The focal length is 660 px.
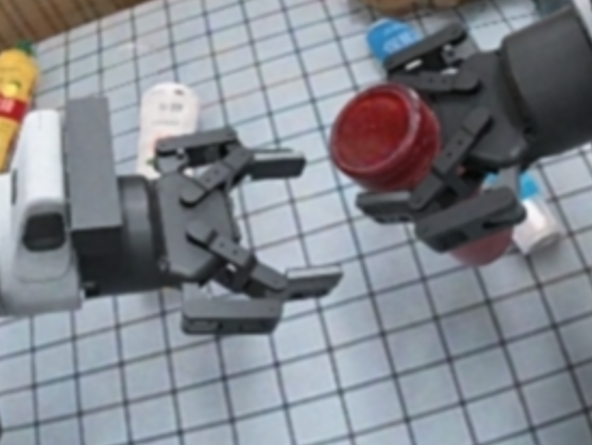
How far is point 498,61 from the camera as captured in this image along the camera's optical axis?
0.363m

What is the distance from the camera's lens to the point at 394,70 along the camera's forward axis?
0.412 m

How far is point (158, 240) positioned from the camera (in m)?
0.389

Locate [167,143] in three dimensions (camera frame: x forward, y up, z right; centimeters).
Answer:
(43.6, 5.3, -8.7)

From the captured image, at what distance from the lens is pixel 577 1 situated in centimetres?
30.7

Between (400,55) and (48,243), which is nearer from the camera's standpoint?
(48,243)

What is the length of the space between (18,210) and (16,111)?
46.5cm

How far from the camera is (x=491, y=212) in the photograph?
1.080 feet

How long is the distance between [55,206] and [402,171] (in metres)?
0.186

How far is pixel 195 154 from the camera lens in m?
0.447

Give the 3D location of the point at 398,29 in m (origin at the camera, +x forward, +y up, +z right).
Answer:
(0.657, 0.201, 0.107)

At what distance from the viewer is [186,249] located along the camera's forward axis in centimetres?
39.3

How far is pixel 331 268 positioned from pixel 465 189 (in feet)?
0.320

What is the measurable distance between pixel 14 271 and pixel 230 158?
0.166 meters

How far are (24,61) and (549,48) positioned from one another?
25.45 inches

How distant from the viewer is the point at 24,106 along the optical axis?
744 millimetres

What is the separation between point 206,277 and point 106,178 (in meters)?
0.095

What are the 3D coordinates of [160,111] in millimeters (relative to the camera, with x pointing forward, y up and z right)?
(637, 111, -134)

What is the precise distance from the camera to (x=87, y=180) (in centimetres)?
32.5
